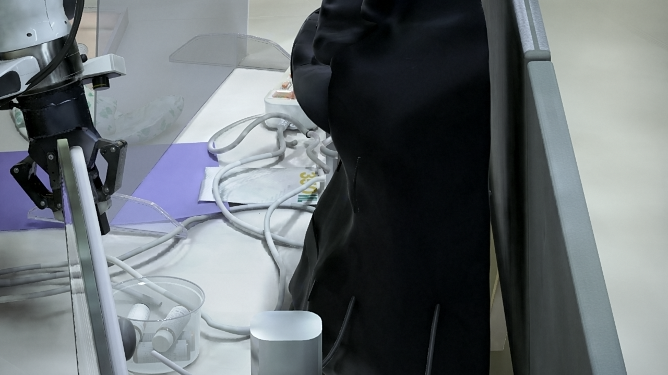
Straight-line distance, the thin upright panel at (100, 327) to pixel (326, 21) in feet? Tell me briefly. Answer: I get 2.9 feet.
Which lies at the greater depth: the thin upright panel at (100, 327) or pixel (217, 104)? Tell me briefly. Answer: My answer is pixel (217, 104).
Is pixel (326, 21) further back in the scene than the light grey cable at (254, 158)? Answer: no
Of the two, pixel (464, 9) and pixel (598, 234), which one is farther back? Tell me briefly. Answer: It would be pixel (598, 234).
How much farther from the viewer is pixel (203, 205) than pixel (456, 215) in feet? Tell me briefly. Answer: I'd say 1.9 feet.
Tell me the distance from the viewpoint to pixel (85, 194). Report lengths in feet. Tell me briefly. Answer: Pixel (85, 194) sits about 7.5 feet away.
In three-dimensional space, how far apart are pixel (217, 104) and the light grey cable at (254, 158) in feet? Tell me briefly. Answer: Looks like 0.9 feet.
